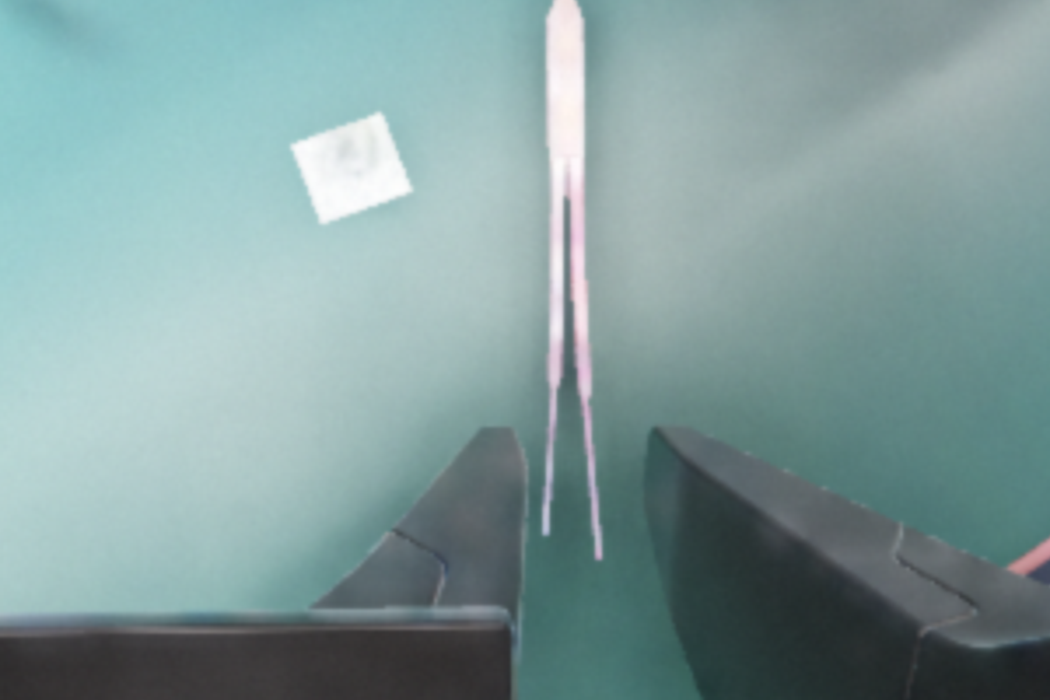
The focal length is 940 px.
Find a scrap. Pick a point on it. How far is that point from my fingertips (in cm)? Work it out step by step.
Where the fingertips would meet: at (579, 471), depth ~ 11.1 cm
Scrap: at (358, 183), depth ~ 12.6 cm
Ahead = object depth - fingertip depth = 12.6 - 11.1 = 1.5 cm
Right of the fingertips ~ -2.7 cm
Down from the fingertips ~ -3.6 cm
Straight-line distance = sqrt(ahead**2 + right**2 + down**2) = sqrt(1.5**2 + (-2.7)**2 + (-3.6)**2) = 4.7 cm
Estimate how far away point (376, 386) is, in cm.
12.6
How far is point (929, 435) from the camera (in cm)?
13.0
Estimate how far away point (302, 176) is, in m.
0.128
